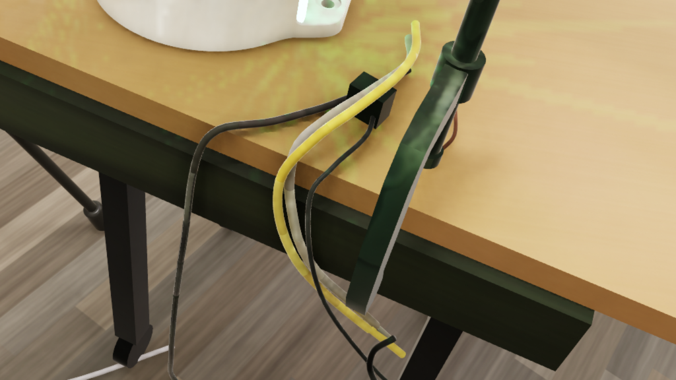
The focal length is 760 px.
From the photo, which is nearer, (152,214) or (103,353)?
(103,353)

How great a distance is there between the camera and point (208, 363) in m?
1.16

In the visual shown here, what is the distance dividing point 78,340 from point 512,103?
2.949ft

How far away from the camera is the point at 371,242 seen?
0.36 metres

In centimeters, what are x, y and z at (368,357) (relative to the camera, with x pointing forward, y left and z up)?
(44.9, -1.8, -9.9)

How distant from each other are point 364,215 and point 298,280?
893mm

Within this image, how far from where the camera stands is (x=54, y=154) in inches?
54.21

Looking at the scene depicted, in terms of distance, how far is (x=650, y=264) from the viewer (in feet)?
1.29

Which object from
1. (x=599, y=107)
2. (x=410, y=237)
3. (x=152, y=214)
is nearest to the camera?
(x=410, y=237)

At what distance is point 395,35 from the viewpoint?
48.3 cm

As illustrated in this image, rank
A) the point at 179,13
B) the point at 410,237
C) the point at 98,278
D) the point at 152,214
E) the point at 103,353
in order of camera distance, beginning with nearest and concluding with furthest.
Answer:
the point at 410,237 → the point at 179,13 → the point at 103,353 → the point at 98,278 → the point at 152,214

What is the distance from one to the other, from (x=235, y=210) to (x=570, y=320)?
193mm

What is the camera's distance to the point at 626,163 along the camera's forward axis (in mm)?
438

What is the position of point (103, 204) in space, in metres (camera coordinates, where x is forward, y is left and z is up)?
(0.866, 0.268, -0.016)

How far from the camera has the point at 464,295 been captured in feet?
1.34

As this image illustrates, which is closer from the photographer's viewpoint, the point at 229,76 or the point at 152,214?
the point at 229,76

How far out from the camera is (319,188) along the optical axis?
41.0 centimetres

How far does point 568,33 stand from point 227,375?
0.82 m

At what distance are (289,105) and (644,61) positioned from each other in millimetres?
247

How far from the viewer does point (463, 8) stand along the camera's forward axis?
513 mm

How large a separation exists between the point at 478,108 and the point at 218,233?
0.93m

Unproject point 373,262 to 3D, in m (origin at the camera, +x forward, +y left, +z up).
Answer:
(0.371, -0.017, -0.035)

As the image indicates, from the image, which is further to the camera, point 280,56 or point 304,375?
point 304,375
